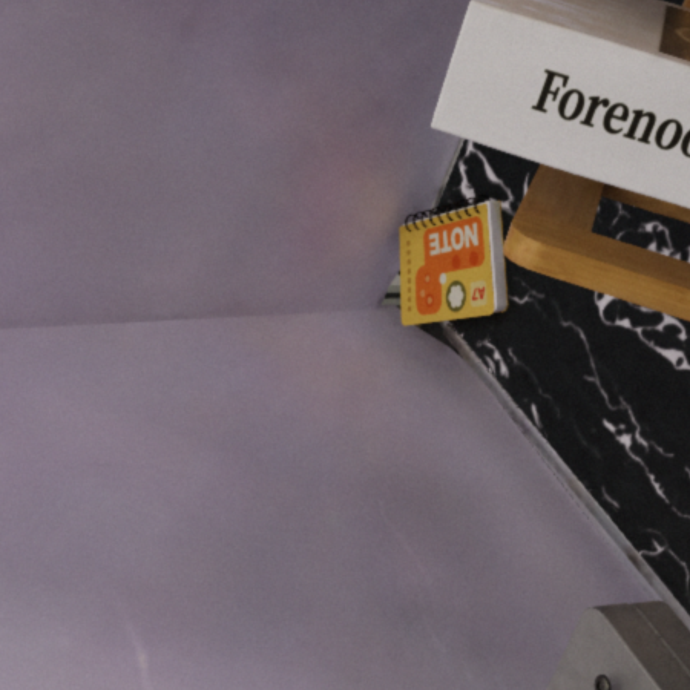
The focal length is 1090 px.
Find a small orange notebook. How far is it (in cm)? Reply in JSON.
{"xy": [453, 250], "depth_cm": 81.3}
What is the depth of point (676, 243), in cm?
64.4
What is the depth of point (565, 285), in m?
0.73
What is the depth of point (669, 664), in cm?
26.2
